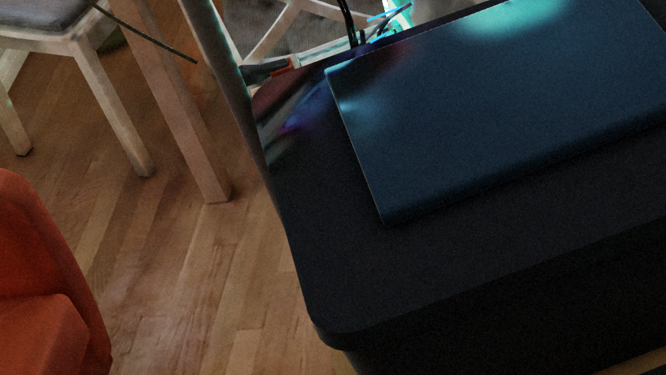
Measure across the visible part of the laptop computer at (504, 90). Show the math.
Physical span ≈ 35.8 cm
Opposite edges: (353, 149), (662, 30)
Span in the image = √((662 - 353)² + (149 - 30)²) = 331 px
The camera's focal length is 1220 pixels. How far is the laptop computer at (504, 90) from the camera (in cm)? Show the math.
Depth = focal length × physical span / span in the image = 1220 × 35.8 / 331 = 132.0 cm
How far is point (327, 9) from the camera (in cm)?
212.3
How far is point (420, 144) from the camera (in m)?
1.275
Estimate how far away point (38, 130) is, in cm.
319.3
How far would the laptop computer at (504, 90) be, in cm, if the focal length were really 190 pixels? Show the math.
Depth = focal length × physical span / span in the image = 190 × 35.8 / 331 = 20.5 cm
